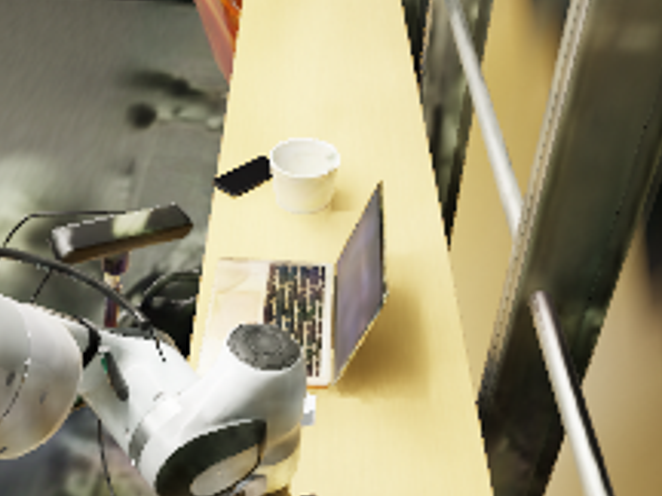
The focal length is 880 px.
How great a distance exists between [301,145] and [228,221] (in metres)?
0.222

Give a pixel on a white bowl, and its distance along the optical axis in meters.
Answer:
(298,182), 1.691 meters

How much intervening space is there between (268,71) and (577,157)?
117.9 centimetres

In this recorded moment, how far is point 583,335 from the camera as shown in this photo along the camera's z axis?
1394 mm

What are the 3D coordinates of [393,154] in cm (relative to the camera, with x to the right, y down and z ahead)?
(14.0, -20.7, 194.1)

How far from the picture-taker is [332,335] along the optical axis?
1.495 m

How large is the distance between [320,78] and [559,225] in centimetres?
107.9

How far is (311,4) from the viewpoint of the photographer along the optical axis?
253.2cm

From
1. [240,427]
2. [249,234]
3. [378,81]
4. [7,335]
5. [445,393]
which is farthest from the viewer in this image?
[378,81]

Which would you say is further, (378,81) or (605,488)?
(378,81)

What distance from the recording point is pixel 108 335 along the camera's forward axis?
806 millimetres

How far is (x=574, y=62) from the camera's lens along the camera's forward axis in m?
1.090

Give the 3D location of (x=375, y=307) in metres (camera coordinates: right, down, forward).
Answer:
(0.066, 0.088, 1.299)

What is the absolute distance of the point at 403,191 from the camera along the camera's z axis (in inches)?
72.21

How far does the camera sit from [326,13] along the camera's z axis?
8.167 ft

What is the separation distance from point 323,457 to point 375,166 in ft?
2.559

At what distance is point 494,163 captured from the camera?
5.289ft

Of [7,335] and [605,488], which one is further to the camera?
[605,488]
